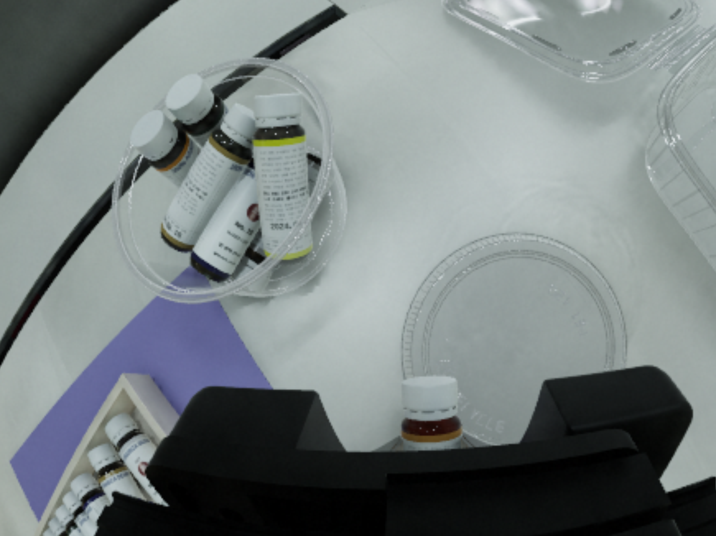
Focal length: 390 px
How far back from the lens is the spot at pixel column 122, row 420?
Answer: Estimated at 204 millimeters.
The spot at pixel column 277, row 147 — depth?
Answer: Somewhere near 156 millimeters.
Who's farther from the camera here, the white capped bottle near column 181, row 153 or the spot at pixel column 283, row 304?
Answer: The spot at pixel column 283, row 304 is deeper.
